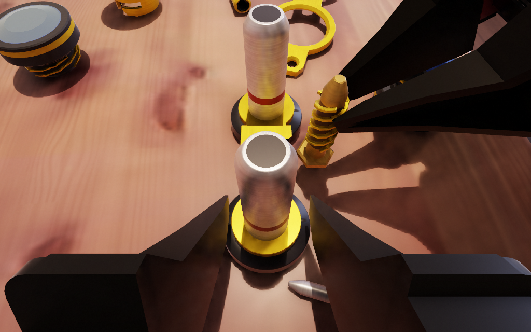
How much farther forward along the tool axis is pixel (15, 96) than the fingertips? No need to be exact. 10 centimeters.
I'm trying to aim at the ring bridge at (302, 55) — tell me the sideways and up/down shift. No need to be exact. 3 centimeters right, then 6 centimeters up.
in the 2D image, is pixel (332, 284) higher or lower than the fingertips Lower.
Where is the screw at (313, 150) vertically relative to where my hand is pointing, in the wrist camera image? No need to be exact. 2 centimeters up.
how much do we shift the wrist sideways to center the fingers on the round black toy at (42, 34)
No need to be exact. 15 centimeters left.
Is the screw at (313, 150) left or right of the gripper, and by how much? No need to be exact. 2 centimeters right.
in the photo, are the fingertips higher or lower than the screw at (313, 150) Lower.
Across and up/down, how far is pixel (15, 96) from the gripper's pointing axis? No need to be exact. 18 centimeters left, then 3 centimeters up.
